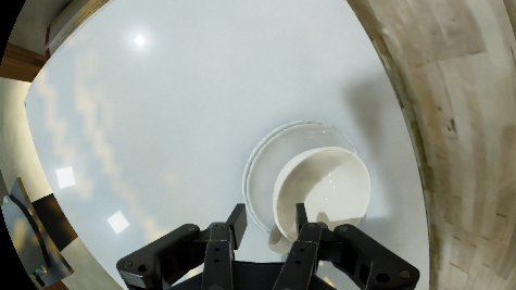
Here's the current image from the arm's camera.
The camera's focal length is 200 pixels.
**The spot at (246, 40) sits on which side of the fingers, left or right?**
Confirmed: left.

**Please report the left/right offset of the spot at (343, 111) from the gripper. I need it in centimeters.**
Maybe 9.3 centimeters to the right.

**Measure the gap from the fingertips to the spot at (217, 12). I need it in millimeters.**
248 millimeters from the fingertips.

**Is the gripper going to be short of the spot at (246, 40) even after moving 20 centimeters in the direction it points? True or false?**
False

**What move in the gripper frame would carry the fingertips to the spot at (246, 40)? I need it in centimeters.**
It's 3.8 centimeters to the left, 17.9 centimeters up and 8.8 centimeters forward.

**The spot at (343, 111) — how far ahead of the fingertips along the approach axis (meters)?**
About 0.120 meters, forward only.

